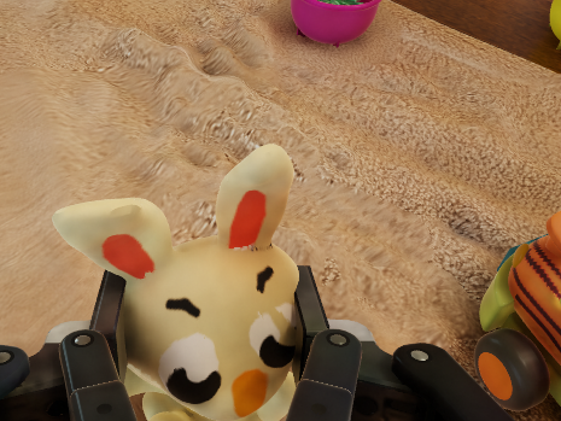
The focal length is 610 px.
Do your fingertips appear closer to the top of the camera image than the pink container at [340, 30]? No.
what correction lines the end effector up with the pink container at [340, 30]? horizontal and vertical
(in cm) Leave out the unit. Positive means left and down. -8.3, -4.9
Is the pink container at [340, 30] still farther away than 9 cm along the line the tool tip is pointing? Yes.
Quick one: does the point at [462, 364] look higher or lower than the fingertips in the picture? Lower.
